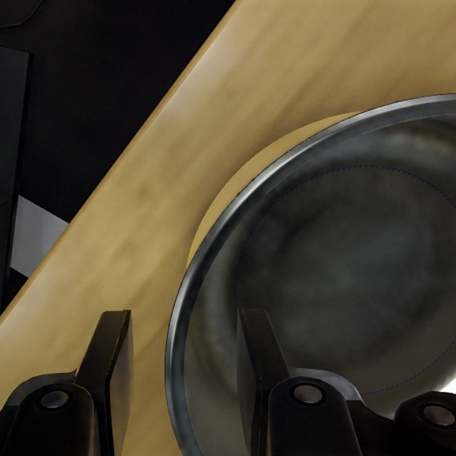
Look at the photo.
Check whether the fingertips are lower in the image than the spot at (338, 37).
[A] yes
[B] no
[A] yes
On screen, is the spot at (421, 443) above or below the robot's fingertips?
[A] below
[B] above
[A] below
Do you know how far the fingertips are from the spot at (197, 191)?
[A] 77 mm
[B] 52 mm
[B] 52 mm
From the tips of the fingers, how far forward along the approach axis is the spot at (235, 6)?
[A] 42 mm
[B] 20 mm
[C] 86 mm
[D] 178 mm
[A] 42 mm
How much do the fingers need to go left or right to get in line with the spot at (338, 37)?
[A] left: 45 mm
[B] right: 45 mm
[B] right: 45 mm
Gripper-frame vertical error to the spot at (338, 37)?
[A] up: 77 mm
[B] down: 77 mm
[A] up: 77 mm
